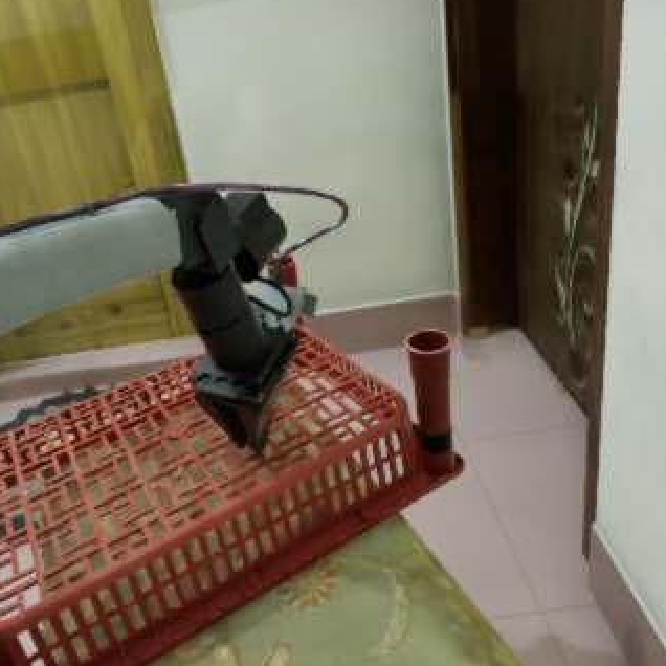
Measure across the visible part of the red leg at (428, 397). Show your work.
Actual size ≈ 13.4 cm
Edge pixels: (428, 328), (428, 452)
Size in pixels = 452 - 328 = 124 px
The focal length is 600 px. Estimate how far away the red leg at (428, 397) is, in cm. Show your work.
Distance from the camera = focal length * actual size / size in pixels = 600 * 13.4 / 124 = 64.8 cm
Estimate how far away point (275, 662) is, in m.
0.488
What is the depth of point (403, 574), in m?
0.543
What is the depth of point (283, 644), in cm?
50.1
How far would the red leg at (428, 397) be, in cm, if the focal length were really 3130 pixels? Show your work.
Distance from the camera = focal length * actual size / size in pixels = 3130 * 13.4 / 124 = 338.2 cm
